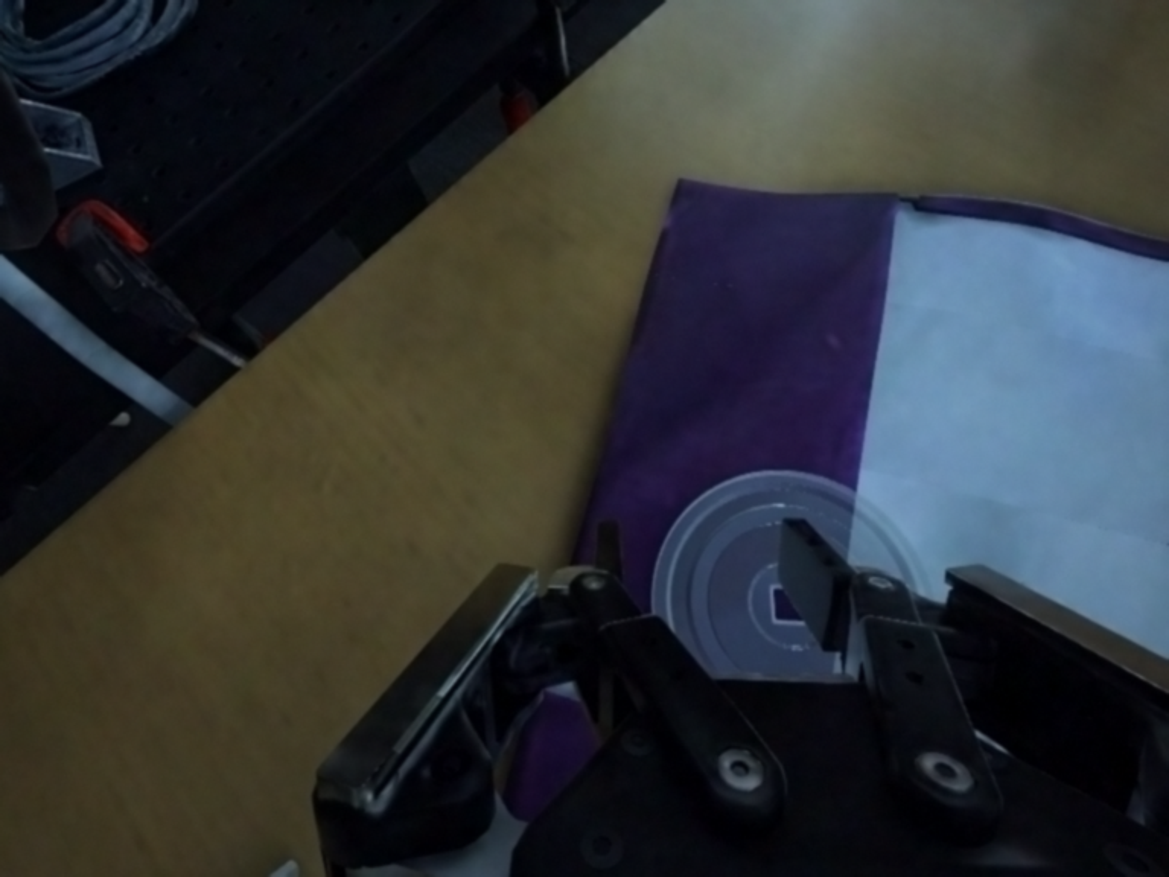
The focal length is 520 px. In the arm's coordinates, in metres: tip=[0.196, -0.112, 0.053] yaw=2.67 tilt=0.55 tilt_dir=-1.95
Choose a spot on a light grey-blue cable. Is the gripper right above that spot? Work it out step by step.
Light grey-blue cable: at (54, 317)
Going straight down, the gripper lands at: (688, 551)
Error right in the image ≈ -0.283 m
Error up in the image ≈ 0.102 m
Image right, in the arm's axes = (cos(yaw), sin(yaw)) = (cos(2.67), sin(2.67)) = (-0.891, 0.454)
Image up, in the arm's axes = (-sin(yaw), cos(yaw)) = (-0.454, -0.891)
Move = error right · image right + error up · image up = -0.283 · (-0.891, 0.454) + 0.102 · (-0.454, -0.891) = (0.206, -0.219) m
Target = tip + move = (0.196, -0.112) + (0.206, -0.219) = (0.402, -0.331) m
Length of the move = √(0.206² + (-0.219)²) = 0.301 m
Lined up (within 0.02 m)? 0.301 ≥ 0.02, so no
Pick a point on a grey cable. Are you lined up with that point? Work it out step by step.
Grey cable: at (127, 52)
Going straight down, the gripper lands at: (688, 551)
Error right in the image ≈ -0.297 m
Error up in the image ≈ 0.268 m
Image right, in the arm's axes = (cos(yaw), sin(yaw)) = (cos(2.67), sin(2.67)) = (-0.891, 0.454)
Image up, in the arm's axes = (-sin(yaw), cos(yaw)) = (-0.454, -0.891)
Move = error right · image right + error up · image up = -0.297 · (-0.891, 0.454) + 0.268 · (-0.454, -0.891) = (0.143, -0.374) m
Target = tip + move = (0.196, -0.112) + (0.143, -0.374) = (0.339, -0.486) m
Length of the move = √(0.143² + (-0.374)²) = 0.400 m
Lined up (within 0.02 m)? 0.400 ≥ 0.02, so no
